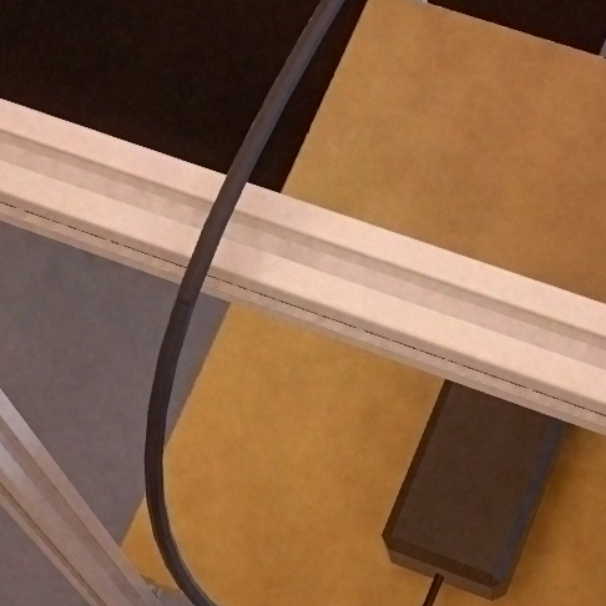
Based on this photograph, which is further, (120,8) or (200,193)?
(120,8)

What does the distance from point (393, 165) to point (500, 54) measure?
0.08 meters

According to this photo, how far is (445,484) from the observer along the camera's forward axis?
0.91m

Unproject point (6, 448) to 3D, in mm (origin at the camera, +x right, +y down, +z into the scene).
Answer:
(-108, 53, 727)

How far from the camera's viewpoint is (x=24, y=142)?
42.5 cm

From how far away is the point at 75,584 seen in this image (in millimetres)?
898

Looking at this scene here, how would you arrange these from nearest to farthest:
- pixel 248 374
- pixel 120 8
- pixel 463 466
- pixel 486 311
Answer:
pixel 486 311, pixel 463 466, pixel 248 374, pixel 120 8

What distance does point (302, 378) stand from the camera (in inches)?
38.51

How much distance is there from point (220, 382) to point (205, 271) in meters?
0.59

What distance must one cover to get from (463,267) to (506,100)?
635 millimetres

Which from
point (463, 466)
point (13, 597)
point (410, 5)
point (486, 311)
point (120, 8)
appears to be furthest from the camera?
point (120, 8)

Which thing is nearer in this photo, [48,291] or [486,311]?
[486,311]

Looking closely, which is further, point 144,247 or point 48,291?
point 48,291

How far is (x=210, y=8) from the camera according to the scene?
4.115 feet

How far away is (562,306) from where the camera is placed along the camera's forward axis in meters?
0.39

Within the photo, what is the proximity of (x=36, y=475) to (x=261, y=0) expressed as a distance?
55.4cm

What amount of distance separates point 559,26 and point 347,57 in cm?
23.1

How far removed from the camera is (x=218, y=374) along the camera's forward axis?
98.3cm

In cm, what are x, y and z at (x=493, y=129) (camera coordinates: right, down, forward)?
(9.7, -8.9, 101.7)

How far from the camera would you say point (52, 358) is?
1182 mm

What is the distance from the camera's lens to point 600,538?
3.064ft

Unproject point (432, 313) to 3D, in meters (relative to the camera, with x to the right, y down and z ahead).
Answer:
(0.026, 0.002, 0.396)

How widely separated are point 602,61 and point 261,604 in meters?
0.33
